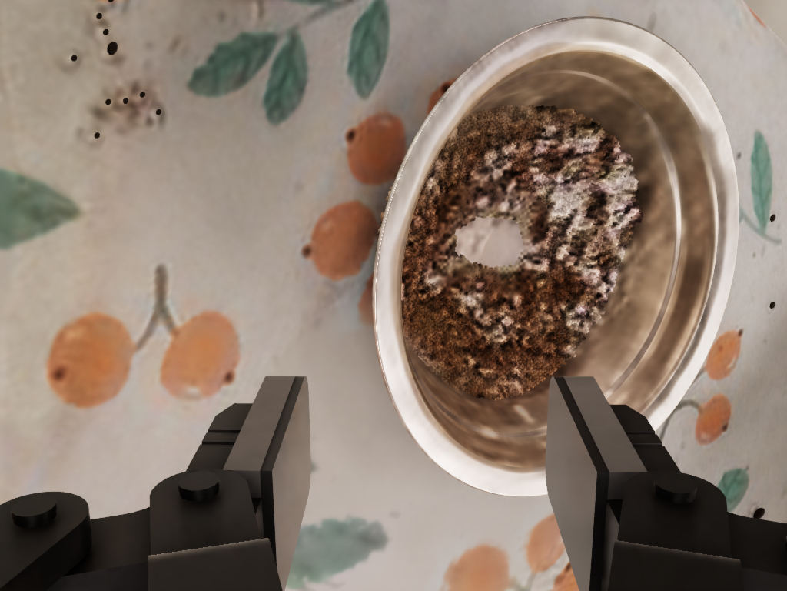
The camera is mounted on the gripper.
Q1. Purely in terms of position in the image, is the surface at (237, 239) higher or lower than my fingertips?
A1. higher

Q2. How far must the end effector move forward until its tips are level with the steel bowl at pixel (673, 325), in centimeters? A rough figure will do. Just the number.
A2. 14

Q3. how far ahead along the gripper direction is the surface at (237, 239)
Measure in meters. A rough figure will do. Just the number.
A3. 0.10

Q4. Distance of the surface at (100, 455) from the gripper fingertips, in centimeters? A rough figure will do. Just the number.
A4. 12

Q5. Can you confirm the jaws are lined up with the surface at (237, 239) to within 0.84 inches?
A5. no

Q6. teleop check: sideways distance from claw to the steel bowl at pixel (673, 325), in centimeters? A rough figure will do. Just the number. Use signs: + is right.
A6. 8

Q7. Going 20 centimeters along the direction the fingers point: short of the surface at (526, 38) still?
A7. no

